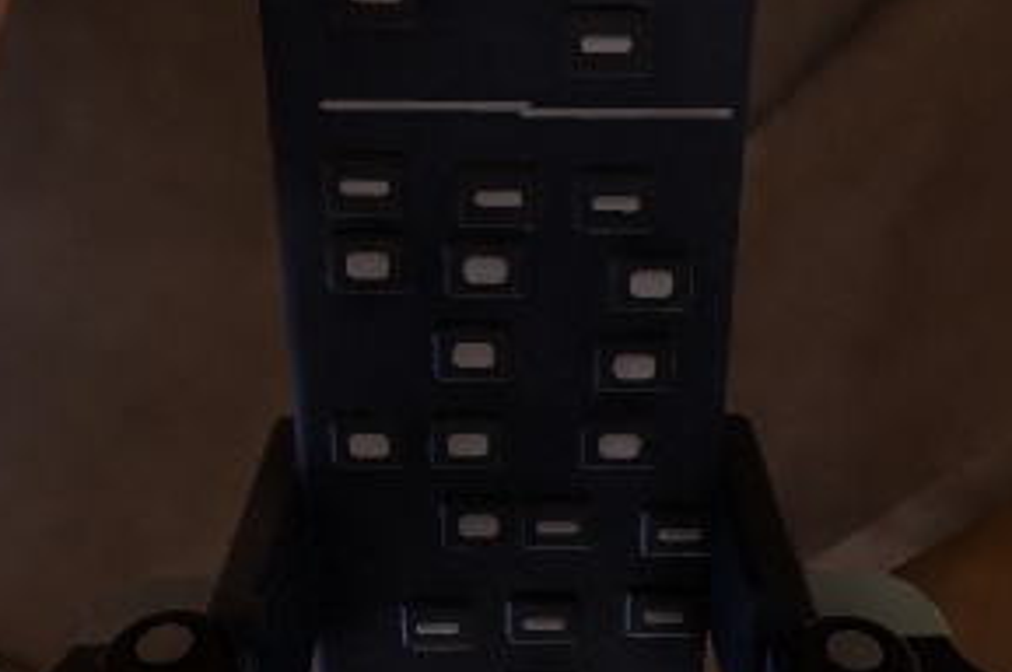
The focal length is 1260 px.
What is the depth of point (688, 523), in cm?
13.6
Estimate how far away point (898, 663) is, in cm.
10.9
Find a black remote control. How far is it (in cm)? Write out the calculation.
Pixel: (470, 404)
Edges: (274, 182), (742, 182)
Span in pixels = 742 - 274 = 468 px
Real span: about 4.5 cm
Depth = focal length * real span / span in pixels = 1260 * 4.5 / 468 = 12.1 cm
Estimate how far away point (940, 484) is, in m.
0.17
